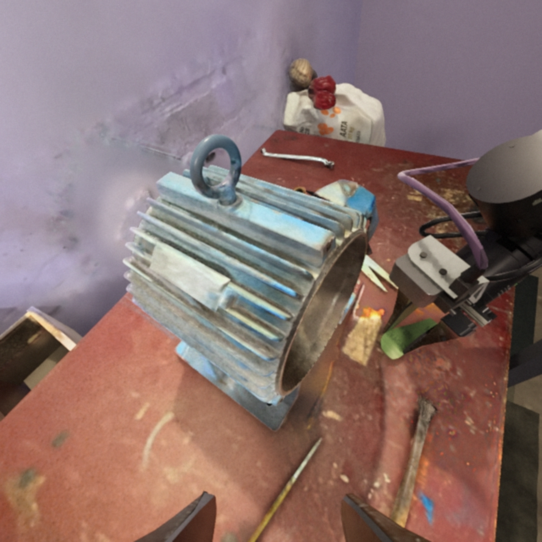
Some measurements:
> lateral/vertical alignment correction for the blue electric motor housing seen at column 224, row 294
left: 0.036 meters, then up: 0.050 meters
> Give the sideways, vertical and forward/back distances from the fingertips to the yellow handled screwdriver seen at column 268, row 513.
left: 0.004 meters, then down: 0.189 meters, then forward: 0.121 meters
> For the fingertips, which is closer: point column 454, row 405 or the brush seen at column 403, row 489?
the brush seen at column 403, row 489
> How far forward, along the gripper's axis, is the blue electric motor housing seen at column 224, row 294 from the tips of the jaws?
about 0.099 meters
> In the camera on the hand, point column 63, row 504 is how much up or down from the gripper center line?
down: 0.219 meters
